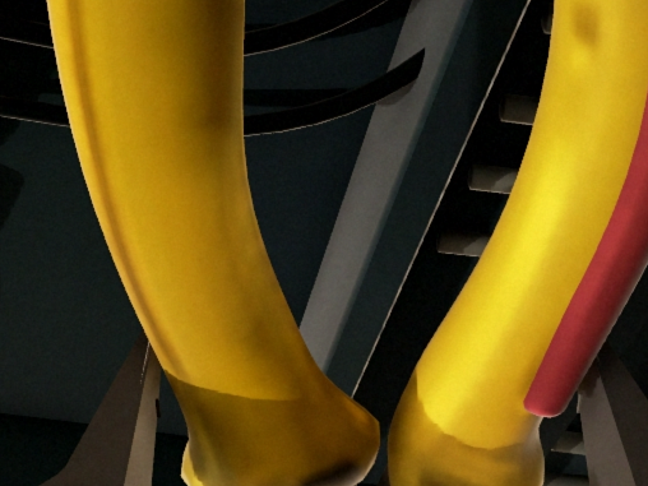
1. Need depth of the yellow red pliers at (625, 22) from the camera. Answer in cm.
about 9.6 centimetres
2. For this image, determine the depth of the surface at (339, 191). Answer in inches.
about 8.8 inches
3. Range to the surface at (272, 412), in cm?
about 13.1 centimetres
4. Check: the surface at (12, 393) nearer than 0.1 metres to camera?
no
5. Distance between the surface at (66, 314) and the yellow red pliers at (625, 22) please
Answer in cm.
about 18.4 centimetres
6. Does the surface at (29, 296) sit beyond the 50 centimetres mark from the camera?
no
